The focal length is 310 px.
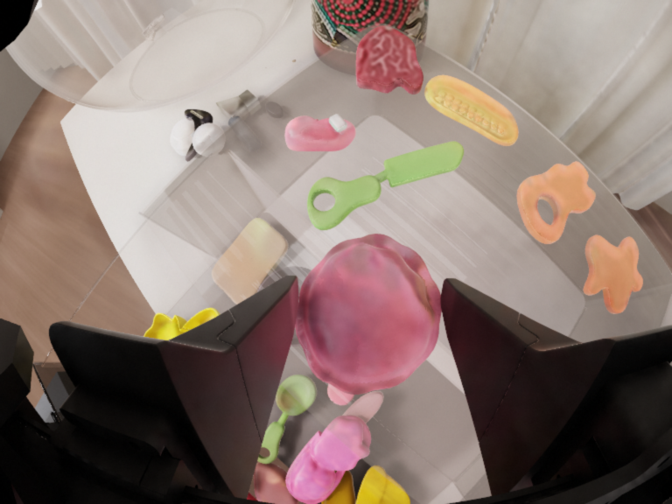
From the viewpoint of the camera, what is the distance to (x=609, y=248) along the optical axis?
0.141m

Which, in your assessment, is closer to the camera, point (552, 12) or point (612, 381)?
point (612, 381)

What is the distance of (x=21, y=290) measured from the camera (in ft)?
3.326

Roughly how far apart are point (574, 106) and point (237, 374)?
2.752 ft

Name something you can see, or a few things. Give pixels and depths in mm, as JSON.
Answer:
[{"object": "red marbled toy", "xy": [381, 63], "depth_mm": 181}, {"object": "yellow orange toy corn", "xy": [488, 123], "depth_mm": 168}, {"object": "pink rounded toy", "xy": [328, 138], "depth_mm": 166}, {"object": "orange star toy", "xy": [617, 284], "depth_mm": 135}, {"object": "pink wavy-edged disc", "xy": [383, 284], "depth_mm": 100}]

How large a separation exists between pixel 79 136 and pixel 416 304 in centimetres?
55.8

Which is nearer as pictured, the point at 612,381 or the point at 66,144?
the point at 612,381

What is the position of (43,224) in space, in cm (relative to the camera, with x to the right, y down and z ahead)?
(-148.8, -14.0, 109.4)

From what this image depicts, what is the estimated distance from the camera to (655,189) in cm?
56.7

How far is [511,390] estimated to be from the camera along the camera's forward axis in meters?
0.061

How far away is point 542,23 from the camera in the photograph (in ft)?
1.304

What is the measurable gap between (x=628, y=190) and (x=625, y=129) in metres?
0.326

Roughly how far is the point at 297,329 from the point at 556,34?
0.696 meters

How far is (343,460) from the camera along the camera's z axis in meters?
0.209

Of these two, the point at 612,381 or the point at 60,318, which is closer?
the point at 612,381

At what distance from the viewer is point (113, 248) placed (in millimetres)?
1022

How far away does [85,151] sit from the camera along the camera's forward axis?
1.162 ft

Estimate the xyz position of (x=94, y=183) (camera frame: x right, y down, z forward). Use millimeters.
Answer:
(-333, -95, 336)
